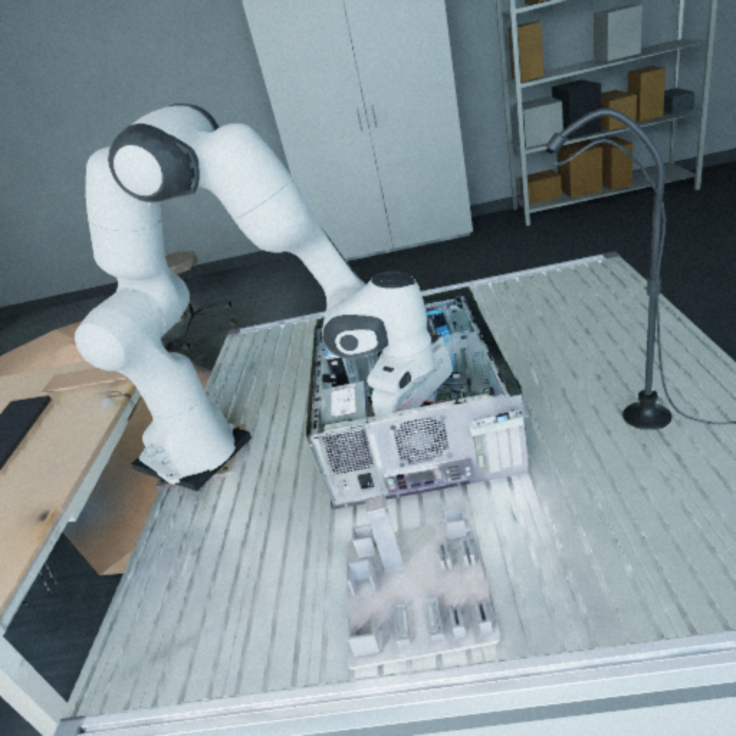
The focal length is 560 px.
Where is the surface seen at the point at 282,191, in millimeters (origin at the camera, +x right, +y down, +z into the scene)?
(-125, -257, 822)

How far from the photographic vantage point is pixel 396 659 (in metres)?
0.753

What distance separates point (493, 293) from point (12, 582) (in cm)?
134.4

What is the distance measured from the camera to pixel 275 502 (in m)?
1.069

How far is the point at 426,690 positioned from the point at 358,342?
50.9 centimetres

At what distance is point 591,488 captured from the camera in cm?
93.4

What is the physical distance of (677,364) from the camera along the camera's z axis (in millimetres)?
1174

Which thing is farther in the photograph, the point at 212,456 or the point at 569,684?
the point at 212,456

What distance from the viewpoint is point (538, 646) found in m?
0.733

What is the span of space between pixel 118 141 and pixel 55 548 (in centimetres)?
209.1

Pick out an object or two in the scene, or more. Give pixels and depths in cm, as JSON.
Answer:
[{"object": "parts holder tray", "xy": [404, 603], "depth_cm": 80.6}]

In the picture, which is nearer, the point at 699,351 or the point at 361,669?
the point at 361,669

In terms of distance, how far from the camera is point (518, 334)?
1388mm

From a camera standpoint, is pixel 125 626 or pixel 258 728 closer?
pixel 258 728

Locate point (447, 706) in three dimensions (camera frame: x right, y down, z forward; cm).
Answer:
(10.1, 42.7, 71.0)

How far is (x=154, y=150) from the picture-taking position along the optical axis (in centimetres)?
74.3

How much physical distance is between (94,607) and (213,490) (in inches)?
48.53

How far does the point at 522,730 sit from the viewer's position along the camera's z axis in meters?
0.780
